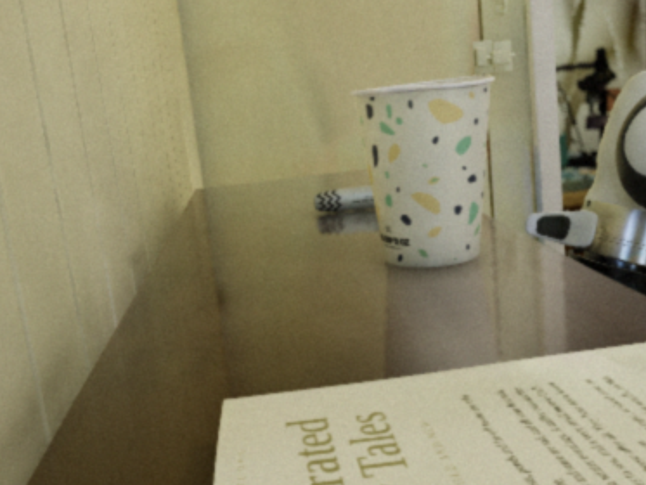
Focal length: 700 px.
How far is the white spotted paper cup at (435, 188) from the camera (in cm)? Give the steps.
True size ~ 11.2 cm
Endpoints: (421, 81), (446, 264)
Size in the image = sqrt((446 - 421)**2 + (264 - 81)**2) = 185 px
Depth = focal length * true size / size in the image = 700 * 11.2 / 185 = 42.4 cm
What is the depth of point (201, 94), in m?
1.35
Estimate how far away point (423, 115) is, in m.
0.40
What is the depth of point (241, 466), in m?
0.18
